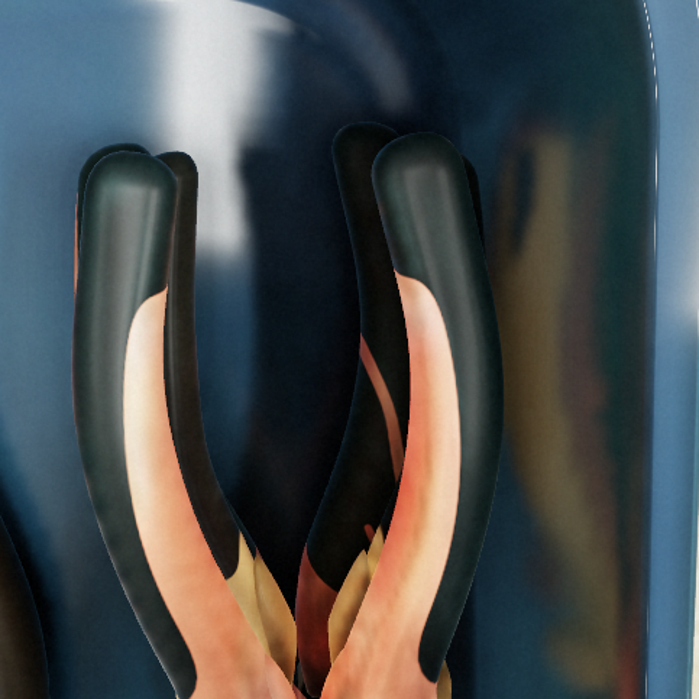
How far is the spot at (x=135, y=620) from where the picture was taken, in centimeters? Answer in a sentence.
It's about 15.1 cm away.

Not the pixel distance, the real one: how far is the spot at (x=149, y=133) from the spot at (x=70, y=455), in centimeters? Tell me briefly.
Estimated: 5.8 cm.

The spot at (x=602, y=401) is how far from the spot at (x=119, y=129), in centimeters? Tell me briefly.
roughly 8.3 cm

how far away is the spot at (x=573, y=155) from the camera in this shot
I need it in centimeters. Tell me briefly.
Around 9.0 cm.

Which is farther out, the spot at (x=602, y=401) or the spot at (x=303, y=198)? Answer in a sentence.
The spot at (x=303, y=198) lies farther out.

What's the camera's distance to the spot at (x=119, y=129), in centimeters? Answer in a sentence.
It's roughly 12.5 cm from the lens.

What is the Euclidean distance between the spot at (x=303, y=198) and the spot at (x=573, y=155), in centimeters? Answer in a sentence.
My estimate is 5.3 cm.

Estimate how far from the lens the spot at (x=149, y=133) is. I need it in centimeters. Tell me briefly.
12.6 cm.

